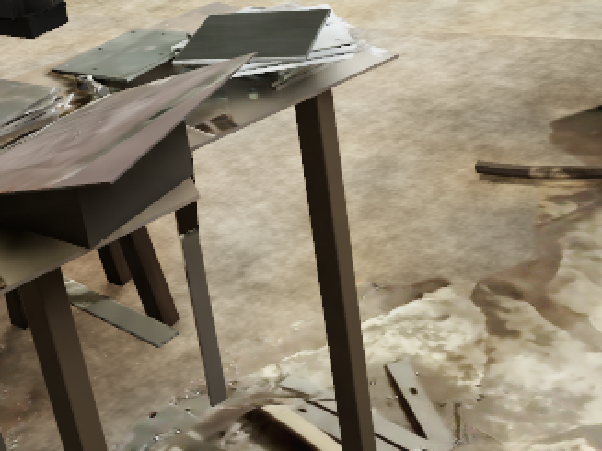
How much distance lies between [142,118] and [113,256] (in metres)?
1.001

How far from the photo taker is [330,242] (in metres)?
1.061

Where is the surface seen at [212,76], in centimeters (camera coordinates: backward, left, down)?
(-83.3, 7.0, -11.8)

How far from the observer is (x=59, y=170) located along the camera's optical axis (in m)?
0.732

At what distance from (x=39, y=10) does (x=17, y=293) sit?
61.8 cm

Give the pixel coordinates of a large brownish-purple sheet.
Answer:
(35,162)

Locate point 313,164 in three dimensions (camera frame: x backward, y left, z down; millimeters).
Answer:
(-1025, -12, -59)

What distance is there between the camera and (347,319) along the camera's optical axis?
1.103m

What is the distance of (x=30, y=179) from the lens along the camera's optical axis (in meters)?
0.741

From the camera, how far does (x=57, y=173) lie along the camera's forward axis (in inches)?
28.44

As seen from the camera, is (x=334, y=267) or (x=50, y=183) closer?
(x=50, y=183)

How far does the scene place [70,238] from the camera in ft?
2.536

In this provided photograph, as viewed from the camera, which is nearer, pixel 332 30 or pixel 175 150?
pixel 175 150

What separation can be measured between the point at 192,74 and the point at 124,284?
96.1 centimetres

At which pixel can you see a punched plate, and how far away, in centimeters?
(102,61), 107.8 centimeters

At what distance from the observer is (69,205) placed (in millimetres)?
755

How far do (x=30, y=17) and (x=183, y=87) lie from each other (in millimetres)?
439

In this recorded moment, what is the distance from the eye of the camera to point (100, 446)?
943mm

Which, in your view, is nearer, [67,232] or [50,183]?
[50,183]
